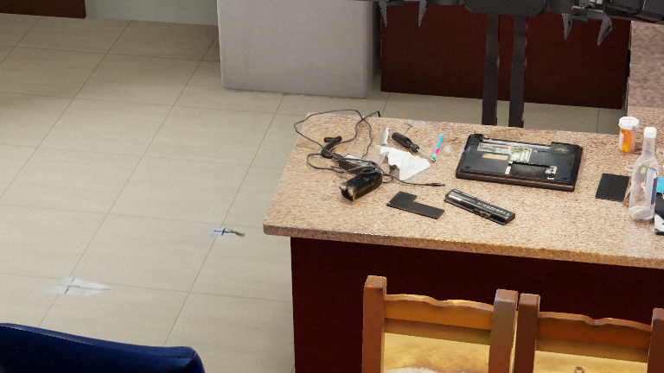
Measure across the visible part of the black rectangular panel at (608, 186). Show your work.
Physical size ≈ 8.1 cm
Opposite edges: (598, 185), (626, 189)
Size in pixels = sqrt((626 - 598)^2 + (189 - 185)^2) = 28 px
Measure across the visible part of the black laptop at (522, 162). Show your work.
Physical size ≈ 34.5 cm
Opposite edges: (461, 155), (579, 169)
Size in pixels = sqrt((579 - 461)^2 + (169 - 155)^2) = 119 px
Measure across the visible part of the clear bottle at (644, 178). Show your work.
Physical size ≈ 6.8 cm
Opposite edges: (632, 177), (657, 180)
Size in pixels = sqrt((657 - 632)^2 + (180 - 177)^2) = 25 px
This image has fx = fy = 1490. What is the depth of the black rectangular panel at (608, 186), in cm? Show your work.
Distance = focal length * physical size / size in pixels = 1490 * 8.1 / 28 = 431.0 cm
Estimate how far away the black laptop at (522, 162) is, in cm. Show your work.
Distance = focal length * physical size / size in pixels = 1490 * 34.5 / 119 = 432.0 cm
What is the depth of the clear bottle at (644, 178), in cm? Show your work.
Distance = focal length * physical size / size in pixels = 1490 * 6.8 / 25 = 405.3 cm
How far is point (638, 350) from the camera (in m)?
3.660
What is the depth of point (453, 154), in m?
4.461
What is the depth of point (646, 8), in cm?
461.1
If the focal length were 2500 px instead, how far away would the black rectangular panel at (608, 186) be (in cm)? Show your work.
Distance = focal length * physical size / size in pixels = 2500 * 8.1 / 28 = 723.2 cm
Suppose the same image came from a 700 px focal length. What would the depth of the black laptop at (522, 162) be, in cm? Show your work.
Distance = focal length * physical size / size in pixels = 700 * 34.5 / 119 = 202.9 cm
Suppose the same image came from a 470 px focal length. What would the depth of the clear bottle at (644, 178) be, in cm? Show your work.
Distance = focal length * physical size / size in pixels = 470 * 6.8 / 25 = 127.8 cm
